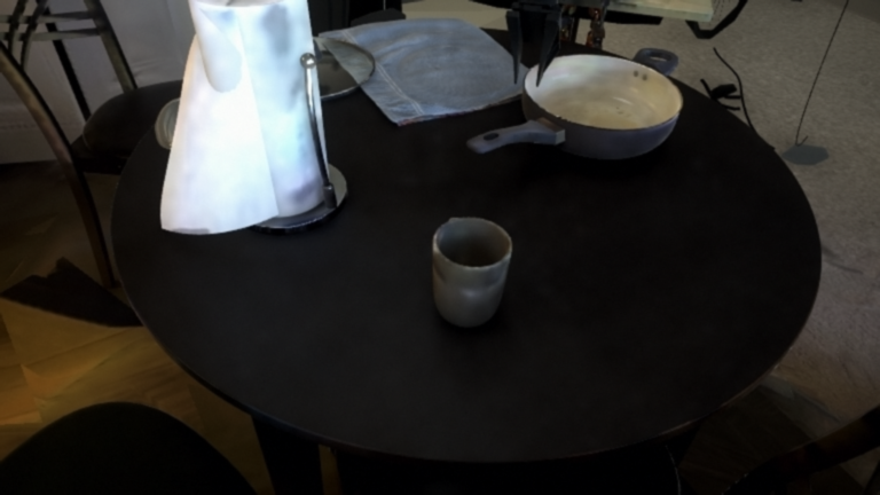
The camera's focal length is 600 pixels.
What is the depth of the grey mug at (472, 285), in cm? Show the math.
Real size ≈ 12.5 cm
Opposite edges: (472, 217), (472, 326)
Size in the image = 326 - 217 = 109 px
Distance from the camera = focal length * real size / size in the image = 600 * 12.5 / 109 = 68.8 cm
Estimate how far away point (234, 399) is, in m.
0.622
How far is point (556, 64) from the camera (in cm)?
110.2
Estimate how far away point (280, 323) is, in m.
0.698
